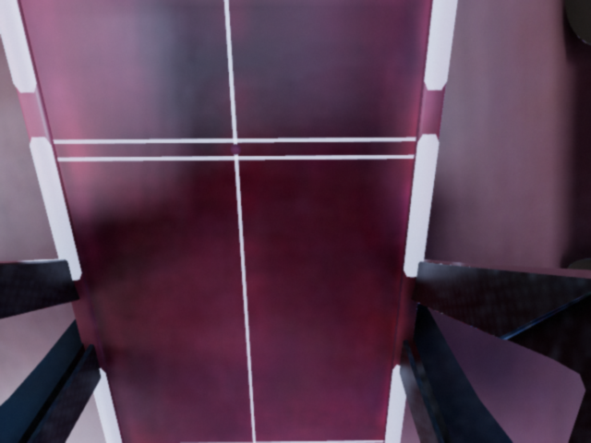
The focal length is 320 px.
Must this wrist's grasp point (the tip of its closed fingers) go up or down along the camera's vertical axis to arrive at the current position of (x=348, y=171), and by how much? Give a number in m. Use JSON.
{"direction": "up", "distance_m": 0.025}

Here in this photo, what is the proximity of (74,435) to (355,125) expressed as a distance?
20.2 cm

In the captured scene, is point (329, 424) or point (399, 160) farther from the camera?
point (329, 424)

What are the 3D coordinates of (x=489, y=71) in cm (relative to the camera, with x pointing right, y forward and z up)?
(6.4, 10.6, 4.9)

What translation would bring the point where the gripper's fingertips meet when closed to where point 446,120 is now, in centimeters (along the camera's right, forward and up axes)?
(6.3, 2.2, 5.1)

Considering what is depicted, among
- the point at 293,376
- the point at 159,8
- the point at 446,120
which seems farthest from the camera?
the point at 446,120

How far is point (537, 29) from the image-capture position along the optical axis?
0.102m

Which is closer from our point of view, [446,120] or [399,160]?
[399,160]

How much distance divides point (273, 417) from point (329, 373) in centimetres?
1.9

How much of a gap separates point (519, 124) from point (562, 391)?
4.63 inches

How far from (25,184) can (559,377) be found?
23.3 centimetres

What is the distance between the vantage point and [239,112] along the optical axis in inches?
2.27

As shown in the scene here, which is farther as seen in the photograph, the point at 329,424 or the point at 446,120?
the point at 446,120

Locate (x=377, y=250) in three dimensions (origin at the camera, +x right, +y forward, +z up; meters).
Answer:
(0.017, 0.066, -0.006)

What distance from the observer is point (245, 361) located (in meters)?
0.075

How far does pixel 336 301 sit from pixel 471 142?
81 millimetres

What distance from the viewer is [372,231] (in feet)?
0.213

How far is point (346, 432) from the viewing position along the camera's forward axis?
0.082m

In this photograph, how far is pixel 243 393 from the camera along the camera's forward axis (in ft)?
0.255

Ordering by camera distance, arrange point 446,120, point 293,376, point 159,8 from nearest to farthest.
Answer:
point 159,8 < point 293,376 < point 446,120

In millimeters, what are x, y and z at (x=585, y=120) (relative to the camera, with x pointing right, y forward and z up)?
(98, 108, 34)

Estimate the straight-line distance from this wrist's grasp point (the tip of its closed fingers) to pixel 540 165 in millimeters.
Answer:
106

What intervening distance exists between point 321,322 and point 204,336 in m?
0.027

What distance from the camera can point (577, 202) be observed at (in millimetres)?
116

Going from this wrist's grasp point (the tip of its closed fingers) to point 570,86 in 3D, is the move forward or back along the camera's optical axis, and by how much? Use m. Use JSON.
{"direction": "forward", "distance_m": 0.017}

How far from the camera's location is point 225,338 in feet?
0.239

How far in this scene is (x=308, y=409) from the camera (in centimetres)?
8.0
